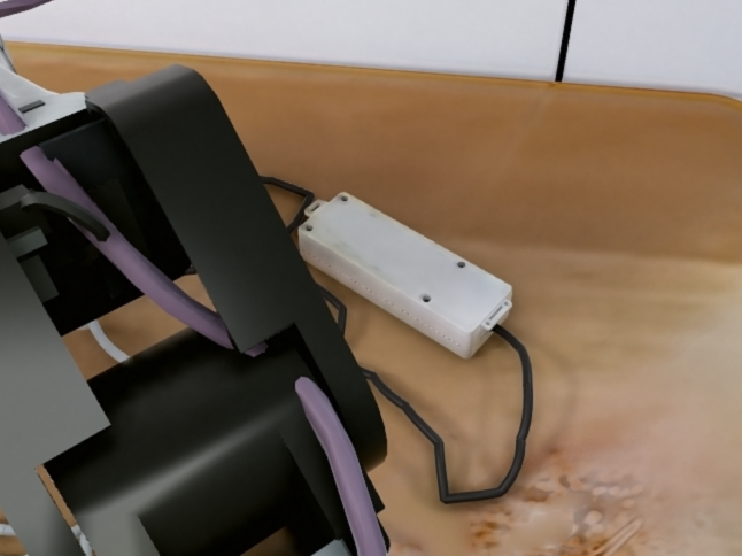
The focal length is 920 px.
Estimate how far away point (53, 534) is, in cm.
20.8
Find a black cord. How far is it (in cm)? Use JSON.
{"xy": [440, 468], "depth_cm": 55.9}
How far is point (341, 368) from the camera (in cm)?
24.0
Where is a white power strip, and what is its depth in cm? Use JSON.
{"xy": [446, 291], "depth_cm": 62.9}
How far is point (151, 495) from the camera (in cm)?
21.8
